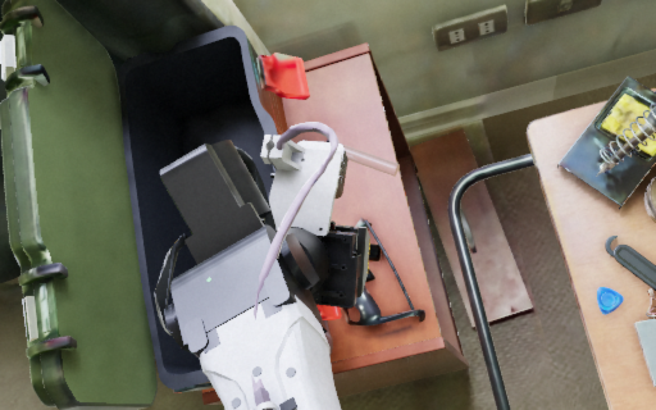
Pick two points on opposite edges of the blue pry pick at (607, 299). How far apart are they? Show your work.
Actual size ≈ 2.4 cm
Edges: (597, 289), (616, 308)
Apparent size = √((616 - 597)² + (308 - 289)²) = 27 px
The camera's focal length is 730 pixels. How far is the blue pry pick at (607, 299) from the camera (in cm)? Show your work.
Distance = focal length × actual size / apparent size = 730 × 2.4 / 27 = 64.9 cm
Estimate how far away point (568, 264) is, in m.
0.72
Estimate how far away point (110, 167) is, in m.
0.80
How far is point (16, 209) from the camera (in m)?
0.63
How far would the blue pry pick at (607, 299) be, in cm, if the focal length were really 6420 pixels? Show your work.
Distance = focal length × actual size / apparent size = 6420 × 2.4 / 27 = 570.7 cm
